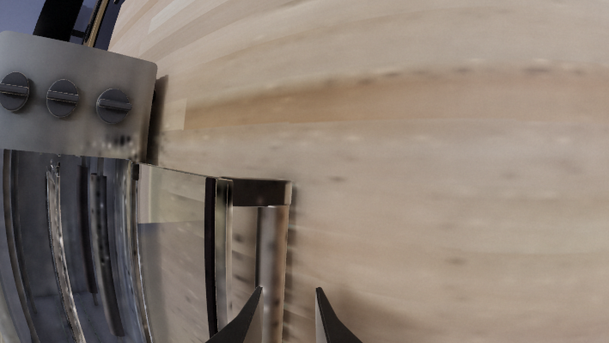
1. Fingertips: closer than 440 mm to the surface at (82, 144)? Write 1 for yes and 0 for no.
1
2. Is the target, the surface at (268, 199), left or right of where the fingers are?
Left
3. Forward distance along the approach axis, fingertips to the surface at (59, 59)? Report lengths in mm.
About 51 mm
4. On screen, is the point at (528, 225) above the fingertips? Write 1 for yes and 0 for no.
1
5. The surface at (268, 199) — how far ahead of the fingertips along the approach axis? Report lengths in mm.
About 31 mm
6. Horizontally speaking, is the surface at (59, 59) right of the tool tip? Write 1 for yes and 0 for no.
0
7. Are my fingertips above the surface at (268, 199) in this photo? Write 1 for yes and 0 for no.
0
